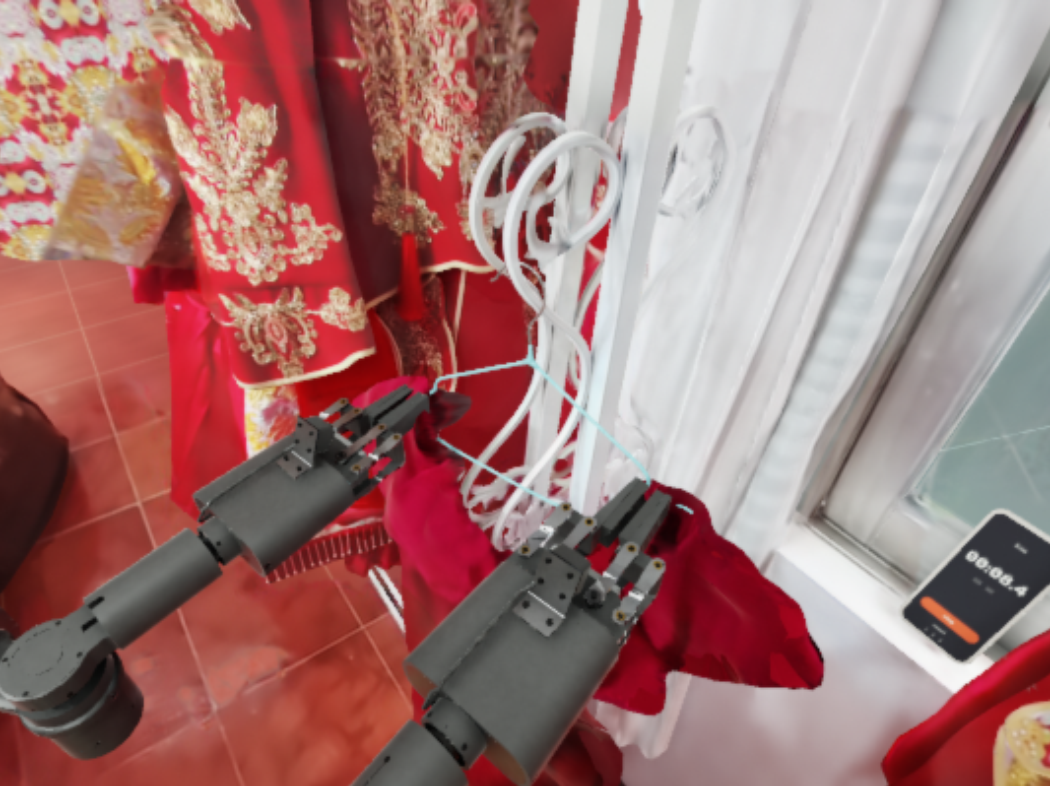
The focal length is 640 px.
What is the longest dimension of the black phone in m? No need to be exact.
0.17m

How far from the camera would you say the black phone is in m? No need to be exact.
0.68m

